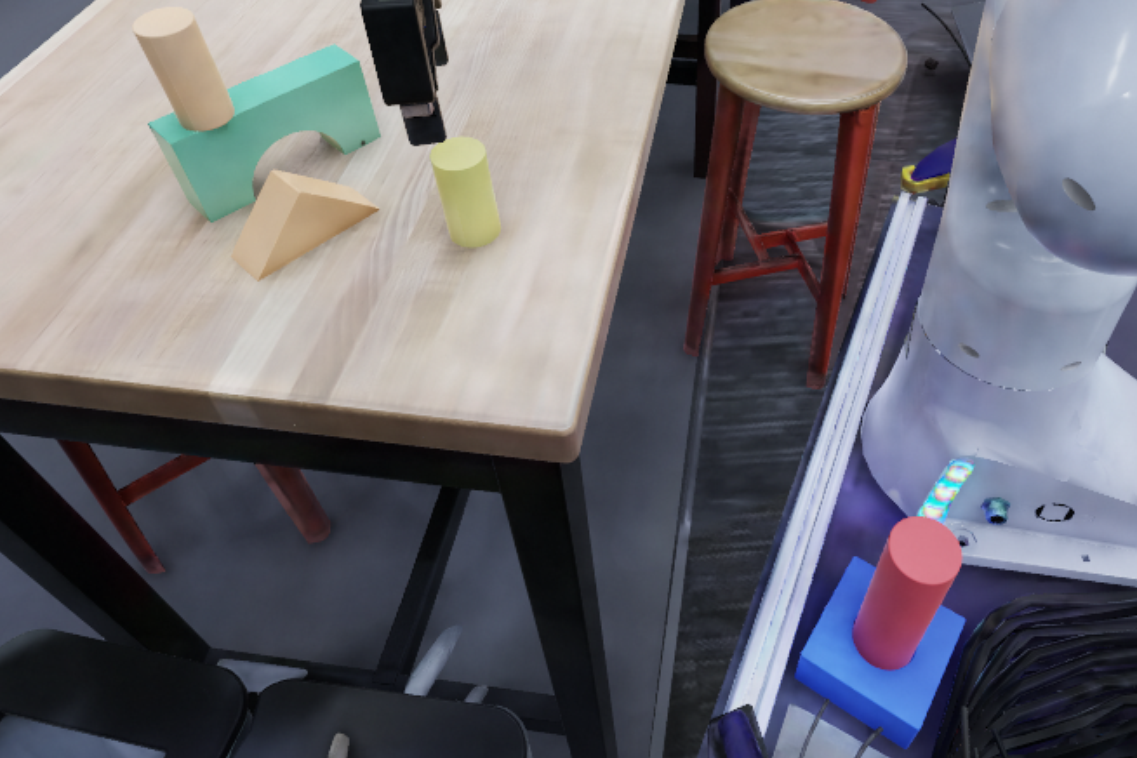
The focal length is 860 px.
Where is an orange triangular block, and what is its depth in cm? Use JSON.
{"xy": [261, 247], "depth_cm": 61.4}
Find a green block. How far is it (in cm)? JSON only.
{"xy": [211, 176], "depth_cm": 63.5}
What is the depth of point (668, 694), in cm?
134.8
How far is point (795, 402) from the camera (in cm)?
174.8
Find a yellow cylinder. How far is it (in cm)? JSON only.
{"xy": [470, 172], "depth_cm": 59.1}
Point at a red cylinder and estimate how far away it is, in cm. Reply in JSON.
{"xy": [927, 576], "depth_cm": 42.4}
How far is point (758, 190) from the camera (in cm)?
221.8
